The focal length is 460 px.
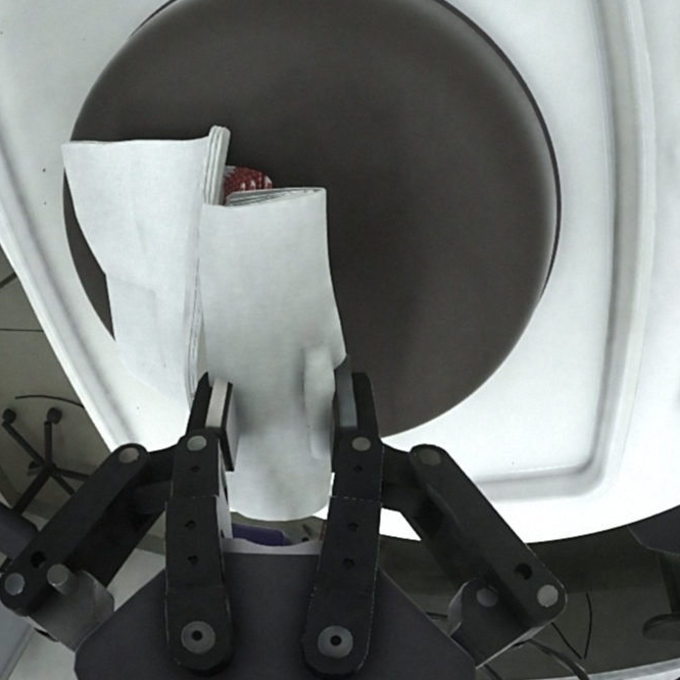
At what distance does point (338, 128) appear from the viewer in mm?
174

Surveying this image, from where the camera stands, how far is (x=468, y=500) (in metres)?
0.11

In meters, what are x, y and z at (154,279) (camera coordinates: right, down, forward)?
(-0.082, -0.026, 0.192)

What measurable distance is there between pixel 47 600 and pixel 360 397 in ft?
0.35

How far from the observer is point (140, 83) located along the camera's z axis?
171 millimetres

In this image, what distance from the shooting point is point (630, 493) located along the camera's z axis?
0.37m

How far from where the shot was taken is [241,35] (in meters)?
0.15

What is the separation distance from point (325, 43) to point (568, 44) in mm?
144

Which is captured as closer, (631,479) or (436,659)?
(436,659)

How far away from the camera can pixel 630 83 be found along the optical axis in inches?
7.03

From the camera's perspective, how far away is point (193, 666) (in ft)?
0.22

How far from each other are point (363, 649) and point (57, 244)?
0.35 m

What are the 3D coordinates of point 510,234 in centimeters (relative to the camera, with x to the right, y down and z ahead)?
(7.5, -4.5, 18.9)

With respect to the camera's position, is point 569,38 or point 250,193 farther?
point 569,38

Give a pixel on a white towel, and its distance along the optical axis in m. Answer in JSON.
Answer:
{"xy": [203, 307], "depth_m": 0.136}

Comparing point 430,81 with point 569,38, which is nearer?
point 430,81

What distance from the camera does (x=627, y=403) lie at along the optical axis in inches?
10.76

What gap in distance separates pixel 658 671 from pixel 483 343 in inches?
40.74
